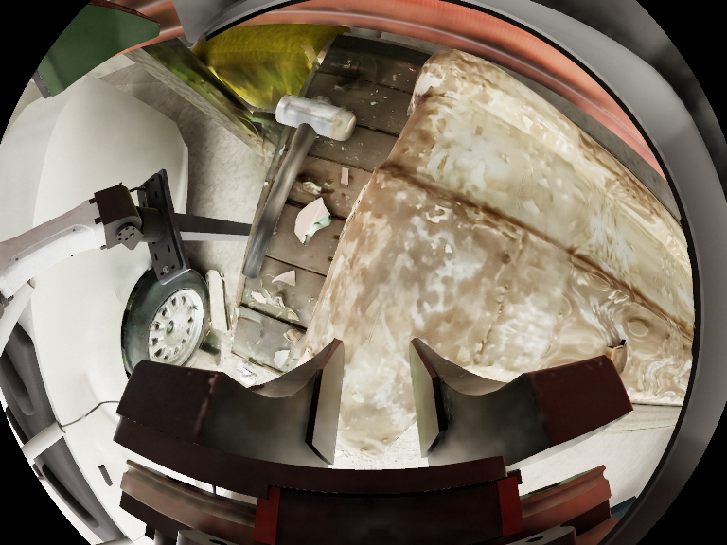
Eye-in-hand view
How far left or right should I steer the arm to line up with the hammer located at (320, 122)? [cm]
Answer:
left by 7.3 centimeters
Estimate the camera's range to the hammer located at (320, 122). [cm]
Answer:
roughly 33.8 centimeters
How far is the spot at pixel (328, 263) from my fingertips? [cm]
Answer:
roughly 27.5 centimeters
Compute the distance along the gripper's forward axis from the finger tips to the spot at pixel (582, 235). [cm]
Answer:
roughly 9.6 centimeters
How far do I need to slide sideways to line up with the spot at pixel (634, 248)? [cm]
Answer:
right by 32.6 centimeters
Do you need to move left to be aligned with the spot at pixel (582, 235)? Answer yes or no.
Answer:
no
